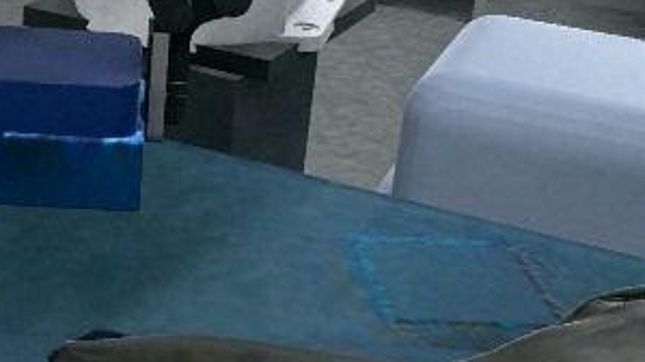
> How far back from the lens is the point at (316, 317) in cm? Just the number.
43
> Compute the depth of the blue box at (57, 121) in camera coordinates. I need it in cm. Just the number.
35
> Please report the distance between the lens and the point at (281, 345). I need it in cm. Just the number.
40
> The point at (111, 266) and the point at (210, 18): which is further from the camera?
point at (111, 266)
